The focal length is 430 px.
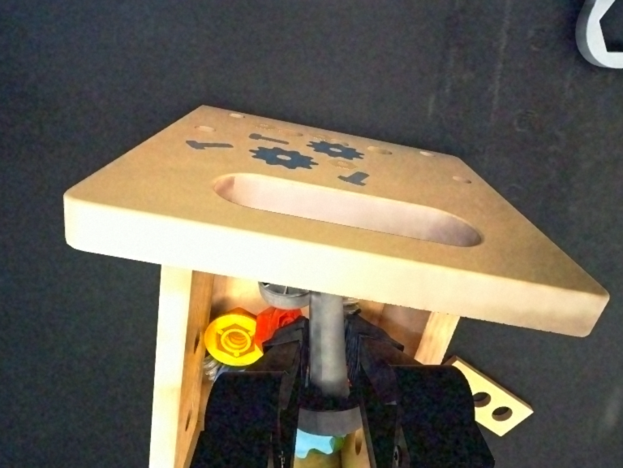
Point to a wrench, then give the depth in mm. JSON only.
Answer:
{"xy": [591, 18], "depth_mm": 182}

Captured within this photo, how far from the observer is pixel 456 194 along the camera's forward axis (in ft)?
0.503

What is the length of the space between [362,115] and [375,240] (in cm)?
12.1

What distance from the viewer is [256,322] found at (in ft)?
0.737

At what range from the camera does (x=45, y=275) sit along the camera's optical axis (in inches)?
9.74

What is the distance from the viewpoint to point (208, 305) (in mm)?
230

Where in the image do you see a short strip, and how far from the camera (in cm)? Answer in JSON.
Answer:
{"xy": [506, 422], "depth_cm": 28.5}

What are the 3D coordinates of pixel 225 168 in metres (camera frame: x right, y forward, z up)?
(-0.026, 0.129, 0.019)

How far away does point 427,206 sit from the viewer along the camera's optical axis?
0.135 metres

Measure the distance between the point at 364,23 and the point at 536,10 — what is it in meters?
0.075

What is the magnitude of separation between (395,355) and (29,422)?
0.927ft

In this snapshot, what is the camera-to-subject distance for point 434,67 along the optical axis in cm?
20.0

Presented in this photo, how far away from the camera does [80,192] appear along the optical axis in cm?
9.5

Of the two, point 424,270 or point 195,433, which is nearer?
point 424,270

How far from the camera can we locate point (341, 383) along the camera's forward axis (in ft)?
0.575

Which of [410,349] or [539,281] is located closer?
[539,281]

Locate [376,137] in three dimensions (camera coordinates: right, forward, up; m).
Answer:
(0.032, 0.214, 0.047)

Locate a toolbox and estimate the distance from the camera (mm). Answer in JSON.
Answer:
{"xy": [400, 260], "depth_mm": 97}

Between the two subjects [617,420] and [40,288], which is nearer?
[40,288]

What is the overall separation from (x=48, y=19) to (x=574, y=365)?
1.126ft
